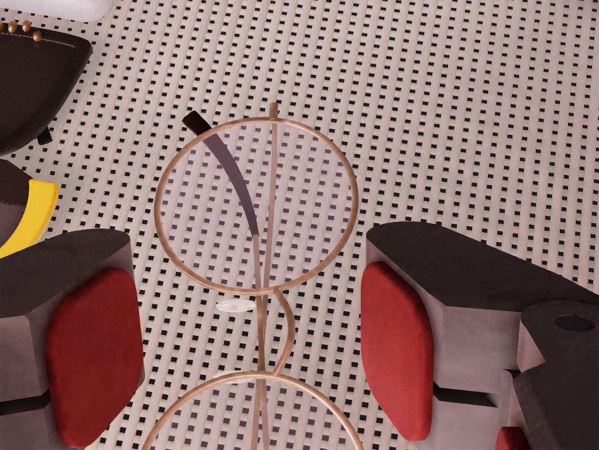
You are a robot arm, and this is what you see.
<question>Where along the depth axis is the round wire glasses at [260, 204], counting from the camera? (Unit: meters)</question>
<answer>About 0.172 meters.</answer>
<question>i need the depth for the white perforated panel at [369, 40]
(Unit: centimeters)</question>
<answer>About 26.4 centimeters.</answer>
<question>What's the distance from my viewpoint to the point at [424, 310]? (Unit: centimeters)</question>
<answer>The depth is 12.6 centimeters.</answer>
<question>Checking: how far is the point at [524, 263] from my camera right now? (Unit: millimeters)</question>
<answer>Estimated at 136 millimeters.</answer>
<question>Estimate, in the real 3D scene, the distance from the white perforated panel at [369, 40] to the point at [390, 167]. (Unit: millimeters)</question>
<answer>approx 51 millimeters</answer>
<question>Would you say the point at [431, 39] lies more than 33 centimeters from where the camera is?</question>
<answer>No</answer>
